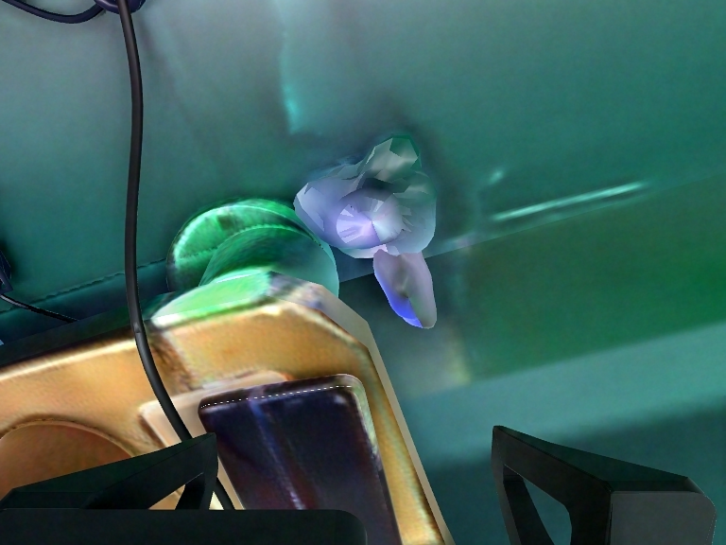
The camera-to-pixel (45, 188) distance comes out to 26.3 cm.
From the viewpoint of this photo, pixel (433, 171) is 25.8 cm away.
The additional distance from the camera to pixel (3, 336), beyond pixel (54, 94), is 7.2 cm.
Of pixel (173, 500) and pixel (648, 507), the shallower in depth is pixel (648, 507).
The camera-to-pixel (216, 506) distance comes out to 27.2 cm.
